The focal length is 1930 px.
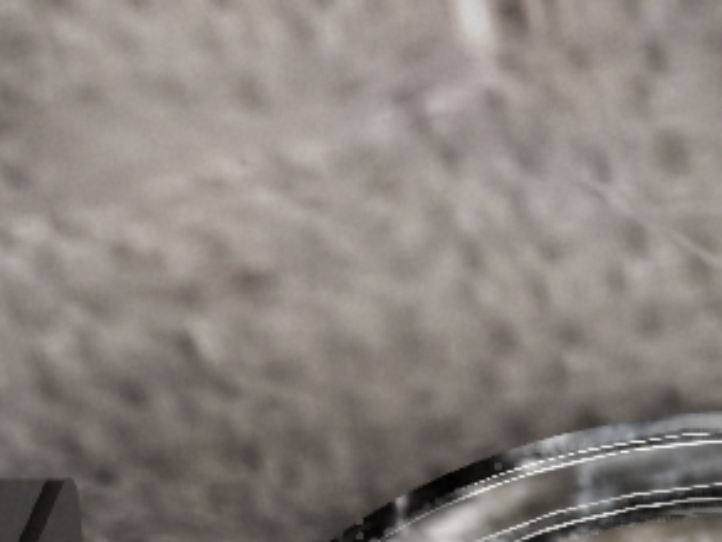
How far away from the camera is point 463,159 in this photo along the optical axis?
18.6 centimetres

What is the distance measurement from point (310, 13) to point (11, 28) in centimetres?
2.8

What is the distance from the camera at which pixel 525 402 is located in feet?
0.671

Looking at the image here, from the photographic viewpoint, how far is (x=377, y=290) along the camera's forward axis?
0.197 meters

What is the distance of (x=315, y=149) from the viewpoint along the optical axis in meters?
0.187

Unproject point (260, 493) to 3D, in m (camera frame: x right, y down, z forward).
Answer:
(-0.011, 0.024, 0.215)

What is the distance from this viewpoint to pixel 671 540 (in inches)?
8.08

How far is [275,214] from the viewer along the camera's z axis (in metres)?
0.192

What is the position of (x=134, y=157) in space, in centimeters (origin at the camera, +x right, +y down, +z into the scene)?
(-2.2, -1.1, 18.8)

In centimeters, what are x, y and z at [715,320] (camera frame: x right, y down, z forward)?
(3.6, 0.5, 19.6)

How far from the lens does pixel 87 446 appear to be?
8.34 inches

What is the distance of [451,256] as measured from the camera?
0.193m

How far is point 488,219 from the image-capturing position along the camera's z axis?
0.625 feet
